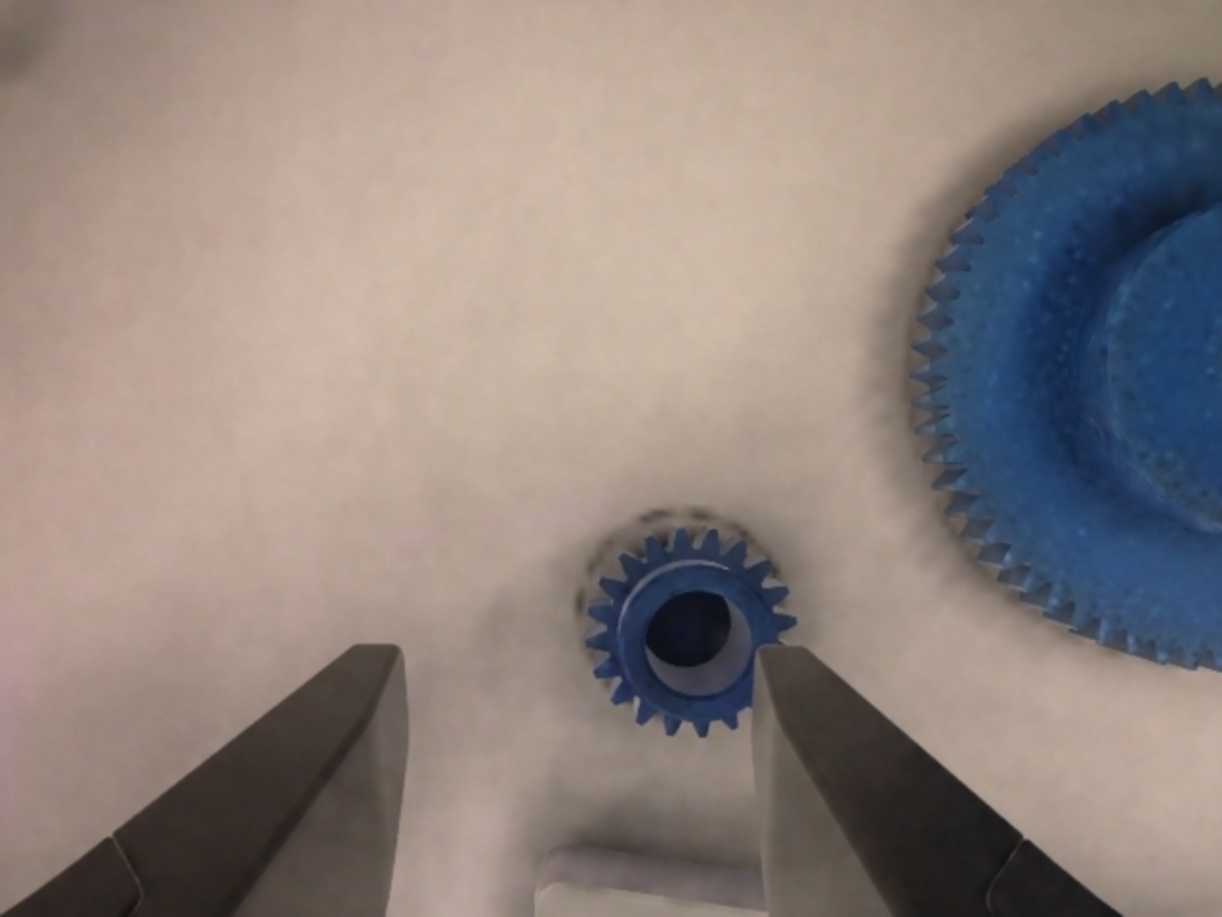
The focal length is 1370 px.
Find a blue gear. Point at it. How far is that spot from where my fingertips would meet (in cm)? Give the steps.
Where the fingertips would meet: at (579, 698), depth ≈ 11.9 cm
Blue gear: at (657, 575), depth ≈ 13.3 cm
Forward = object depth − fingertip depth = 13.3 − 11.9 = 1.4 cm
Right of the fingertips ≈ 0.7 cm
Down from the fingertips ≈ -0.9 cm
Distance = √(forward² + right² + down²) = √(1.4² + 0.7² + (-0.9)²) = 1.8 cm
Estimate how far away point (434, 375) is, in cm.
15.3
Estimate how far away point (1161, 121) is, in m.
0.14
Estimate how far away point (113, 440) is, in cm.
15.3
